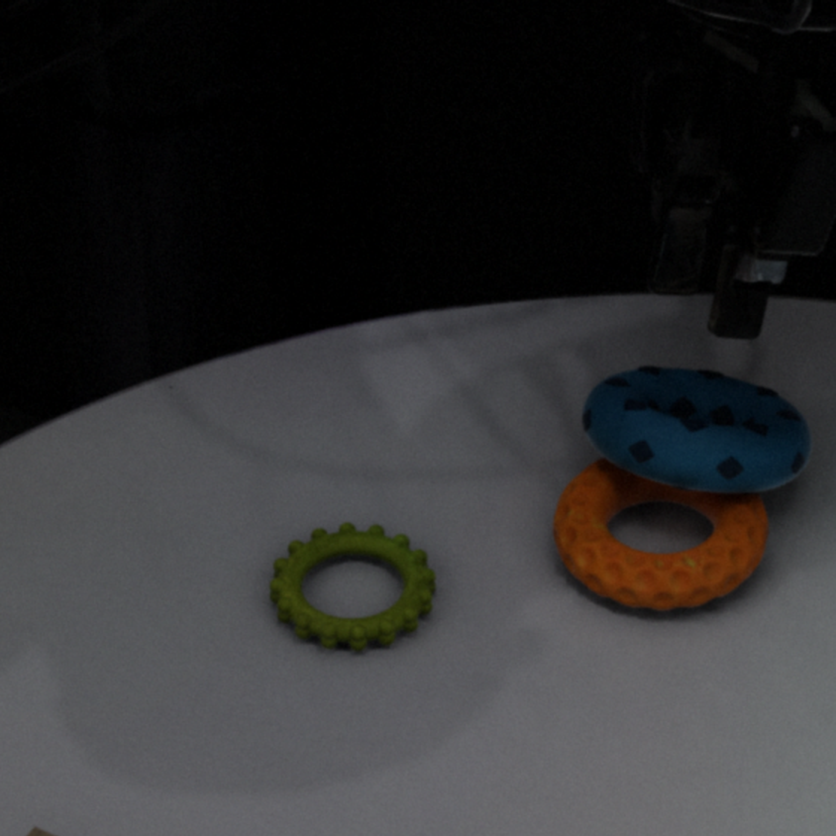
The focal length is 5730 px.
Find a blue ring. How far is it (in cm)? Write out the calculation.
Position in the image: (645, 411)
Edge pixels: (582, 421), (811, 439)
Apparent size = √((811 - 582)² + (439 - 421)²) = 230 px
Real size ≈ 9.6 cm
Distance from the camera = focal length × real size / apparent size = 5730 × 9.6 / 230 = 239.2 cm
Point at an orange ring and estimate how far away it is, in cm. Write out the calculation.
Position in the image: (700, 574)
Edge pixels: (553, 518), (758, 563)
Apparent size = √((758 - 553)² + (563 - 518)²) = 210 px
Real size ≈ 8.7 cm
Distance from the camera = focal length × real size / apparent size = 5730 × 8.7 / 210 = 237.4 cm
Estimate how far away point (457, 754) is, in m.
2.292
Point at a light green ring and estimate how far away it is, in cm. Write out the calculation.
Position in the image: (333, 627)
Edge pixels: (270, 582), (434, 591)
Apparent size = √((434 - 270)² + (591 - 582)²) = 164 px
Real size ≈ 6.7 cm
Distance from the camera = focal length × real size / apparent size = 5730 × 6.7 / 164 = 234.1 cm
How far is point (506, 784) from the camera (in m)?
2.280
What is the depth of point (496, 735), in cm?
230.0
